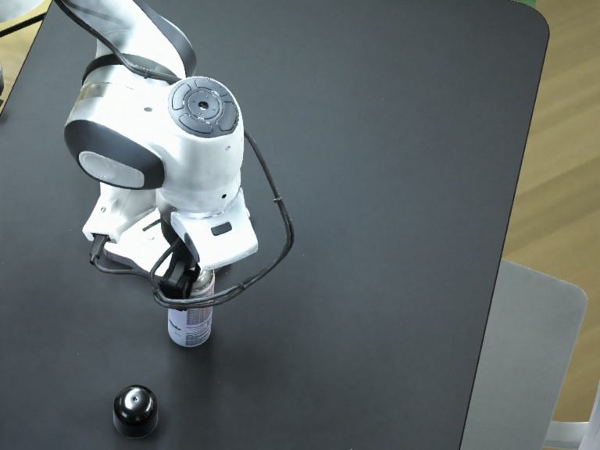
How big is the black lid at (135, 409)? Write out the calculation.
Real span ≈ 6.6 cm
Edges: (135, 384), (135, 438)
Span in the image = 438 − 384 = 54 px
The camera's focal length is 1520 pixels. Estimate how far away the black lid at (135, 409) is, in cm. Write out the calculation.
Depth = focal length × real span ÷ span in the image = 1520 × 6.6 ÷ 54 = 185.8 cm
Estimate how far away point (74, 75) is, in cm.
205.9
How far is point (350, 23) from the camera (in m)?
2.15
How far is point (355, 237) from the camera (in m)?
1.96
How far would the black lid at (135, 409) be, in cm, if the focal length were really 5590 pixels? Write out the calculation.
Depth = focal length × real span ÷ span in the image = 5590 × 6.6 ÷ 54 = 683.2 cm
